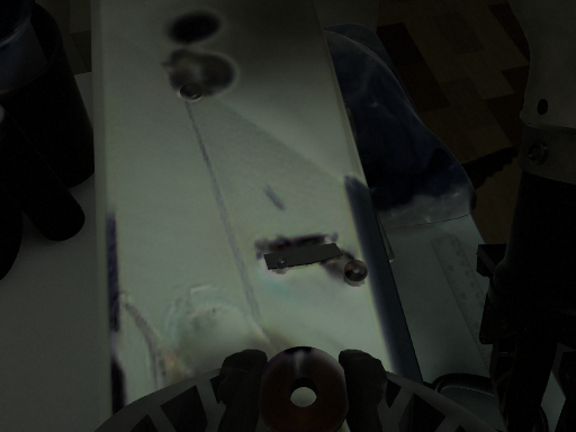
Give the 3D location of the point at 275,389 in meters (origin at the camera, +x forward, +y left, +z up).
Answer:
(0.112, 0.003, -0.039)

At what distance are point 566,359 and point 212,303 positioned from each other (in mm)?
167

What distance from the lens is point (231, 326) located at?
0.158 m

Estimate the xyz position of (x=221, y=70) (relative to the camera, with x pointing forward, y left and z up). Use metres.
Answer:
(0.222, 0.029, 0.064)

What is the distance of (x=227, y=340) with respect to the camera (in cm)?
15.5

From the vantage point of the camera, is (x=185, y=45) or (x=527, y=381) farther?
(x=527, y=381)

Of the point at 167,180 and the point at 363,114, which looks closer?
the point at 167,180

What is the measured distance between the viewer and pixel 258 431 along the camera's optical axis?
136mm

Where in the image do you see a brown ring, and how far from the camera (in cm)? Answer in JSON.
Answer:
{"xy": [329, 379], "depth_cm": 11.3}

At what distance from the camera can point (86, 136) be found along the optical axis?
0.446 metres

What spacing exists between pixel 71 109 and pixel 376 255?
0.330 meters

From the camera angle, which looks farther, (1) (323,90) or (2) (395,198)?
(2) (395,198)

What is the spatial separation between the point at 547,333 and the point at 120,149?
195 mm

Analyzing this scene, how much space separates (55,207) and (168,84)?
0.787 ft

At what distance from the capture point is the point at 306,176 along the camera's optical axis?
189 millimetres

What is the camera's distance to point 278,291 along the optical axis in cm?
16.4

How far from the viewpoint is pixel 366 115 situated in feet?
1.494

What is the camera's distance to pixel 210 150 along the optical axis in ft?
0.646
